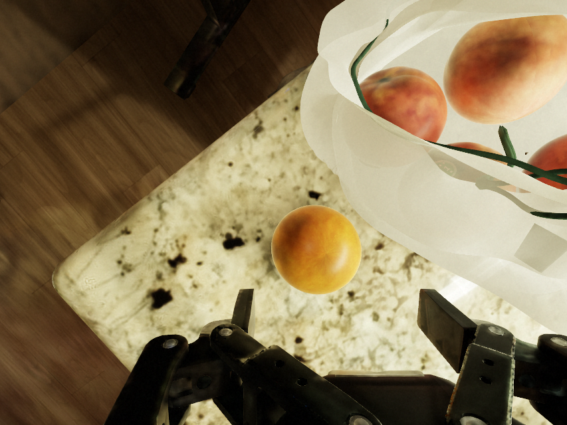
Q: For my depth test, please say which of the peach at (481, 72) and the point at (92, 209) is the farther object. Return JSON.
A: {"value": "point at (92, 209)"}
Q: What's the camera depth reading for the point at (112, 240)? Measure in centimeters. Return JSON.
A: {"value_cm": 23.6}
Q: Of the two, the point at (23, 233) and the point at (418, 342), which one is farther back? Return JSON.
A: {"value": "point at (23, 233)"}
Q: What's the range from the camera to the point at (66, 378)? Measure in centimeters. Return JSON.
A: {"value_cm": 124.6}
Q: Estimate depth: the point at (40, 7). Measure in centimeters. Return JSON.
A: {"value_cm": 103.3}
